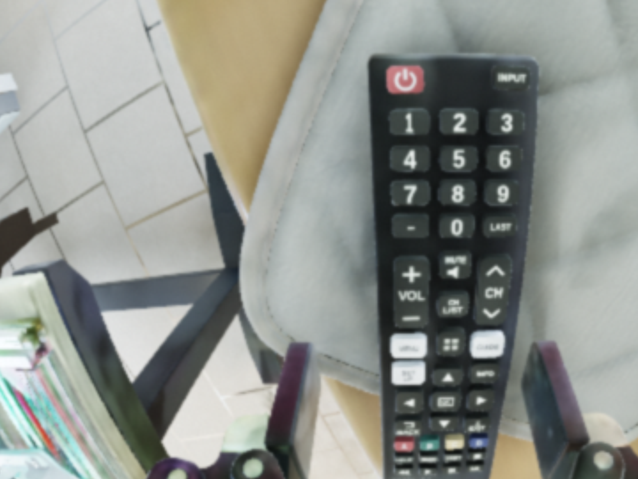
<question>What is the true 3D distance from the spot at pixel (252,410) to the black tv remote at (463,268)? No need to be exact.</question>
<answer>139 cm.</answer>
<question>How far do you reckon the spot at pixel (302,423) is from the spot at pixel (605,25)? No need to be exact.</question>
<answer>15 cm.</answer>
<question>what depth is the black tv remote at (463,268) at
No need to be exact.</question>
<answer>11 cm.</answer>
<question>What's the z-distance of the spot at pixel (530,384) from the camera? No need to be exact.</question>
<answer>11 cm.</answer>
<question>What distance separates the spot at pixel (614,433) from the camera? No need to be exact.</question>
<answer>8 cm.</answer>
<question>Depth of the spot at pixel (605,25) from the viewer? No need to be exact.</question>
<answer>10 cm.</answer>
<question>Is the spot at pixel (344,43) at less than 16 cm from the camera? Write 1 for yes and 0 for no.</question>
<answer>1</answer>
